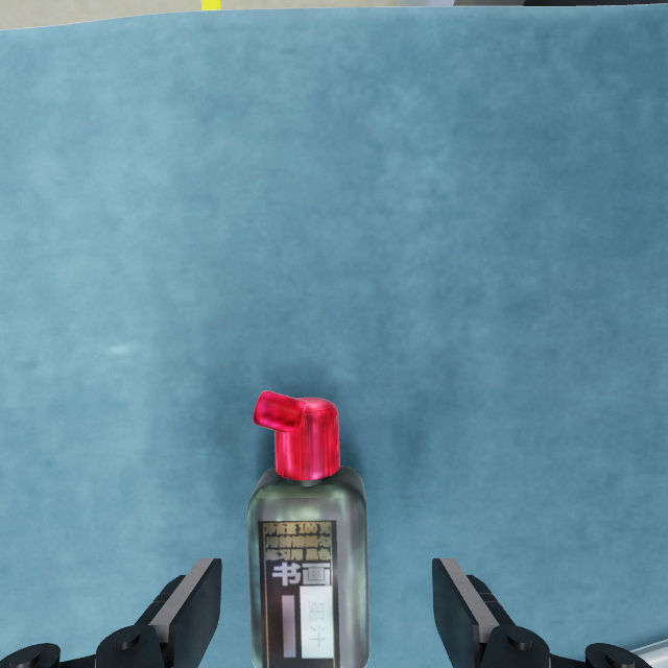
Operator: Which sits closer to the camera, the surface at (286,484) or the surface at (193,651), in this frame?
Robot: the surface at (193,651)
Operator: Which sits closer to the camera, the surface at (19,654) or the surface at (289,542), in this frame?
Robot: the surface at (19,654)
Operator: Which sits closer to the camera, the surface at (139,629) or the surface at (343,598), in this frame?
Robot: the surface at (139,629)
